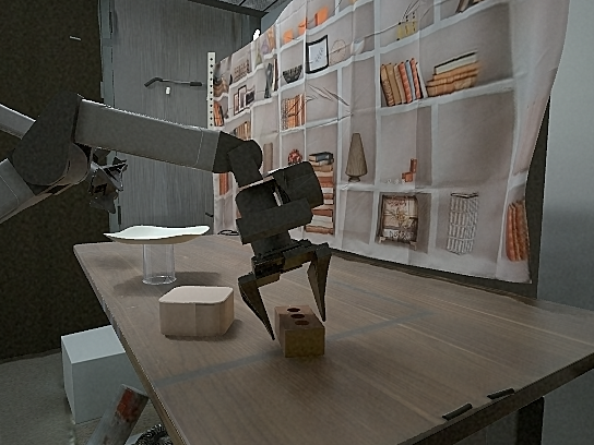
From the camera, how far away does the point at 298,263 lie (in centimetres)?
54.7

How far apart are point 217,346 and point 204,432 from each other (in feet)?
0.652

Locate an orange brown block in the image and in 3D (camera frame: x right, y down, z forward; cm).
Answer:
[298, 326], at (0.2, 13.9, 53.0)

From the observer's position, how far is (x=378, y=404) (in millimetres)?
415

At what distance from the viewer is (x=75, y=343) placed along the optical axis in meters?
1.978

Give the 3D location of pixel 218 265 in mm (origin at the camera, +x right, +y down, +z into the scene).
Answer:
(-221, 123, 1117)

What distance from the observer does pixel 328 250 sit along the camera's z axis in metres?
0.517

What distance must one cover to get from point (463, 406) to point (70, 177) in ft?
1.794

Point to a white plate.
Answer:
[157, 235]

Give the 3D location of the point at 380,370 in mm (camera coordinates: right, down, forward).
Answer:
(102, 182, 491)

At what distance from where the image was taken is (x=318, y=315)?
69.3cm

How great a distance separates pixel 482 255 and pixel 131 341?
0.700 m

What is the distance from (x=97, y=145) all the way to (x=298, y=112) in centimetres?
96.0

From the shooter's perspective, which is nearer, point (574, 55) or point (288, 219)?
point (288, 219)

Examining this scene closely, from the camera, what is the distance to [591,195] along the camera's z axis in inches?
55.66

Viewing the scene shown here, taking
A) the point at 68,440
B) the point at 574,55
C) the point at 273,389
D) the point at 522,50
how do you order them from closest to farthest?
the point at 273,389 < the point at 522,50 < the point at 574,55 < the point at 68,440

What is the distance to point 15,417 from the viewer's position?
1.833 metres

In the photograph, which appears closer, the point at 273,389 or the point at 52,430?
the point at 273,389

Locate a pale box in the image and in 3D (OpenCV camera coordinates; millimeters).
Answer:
[214,311], at (-123, 133, 589)

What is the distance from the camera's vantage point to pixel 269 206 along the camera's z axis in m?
0.559

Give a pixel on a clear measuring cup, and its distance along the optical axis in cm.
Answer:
(157, 272), 90.4 cm
